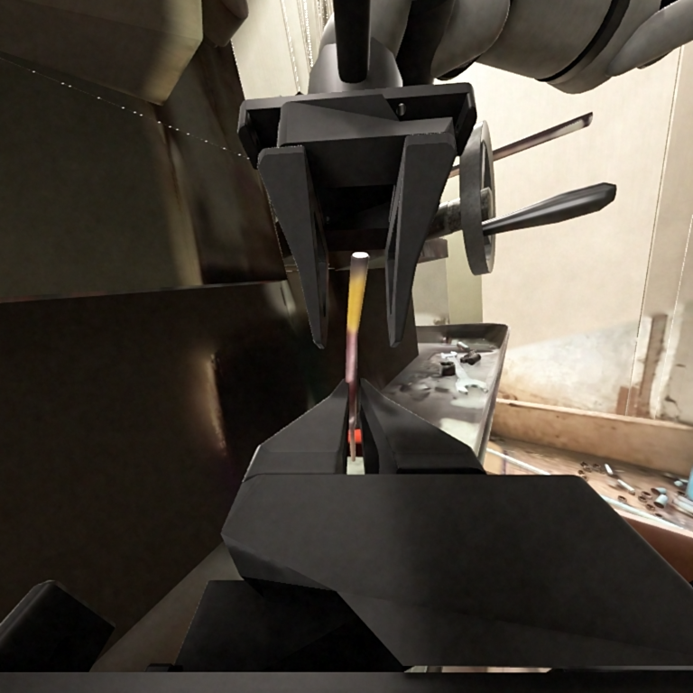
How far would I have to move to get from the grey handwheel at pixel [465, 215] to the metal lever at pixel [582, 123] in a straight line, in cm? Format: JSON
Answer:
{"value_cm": 35.9}
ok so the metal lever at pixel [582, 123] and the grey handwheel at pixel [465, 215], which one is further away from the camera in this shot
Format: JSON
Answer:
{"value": "metal lever"}
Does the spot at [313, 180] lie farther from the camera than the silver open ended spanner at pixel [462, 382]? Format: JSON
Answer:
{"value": false}
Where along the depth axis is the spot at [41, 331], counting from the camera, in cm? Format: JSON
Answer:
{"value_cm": 10.8}
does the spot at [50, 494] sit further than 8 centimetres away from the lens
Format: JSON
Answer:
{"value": true}
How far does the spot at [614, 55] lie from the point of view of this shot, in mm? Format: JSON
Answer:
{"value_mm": 207}
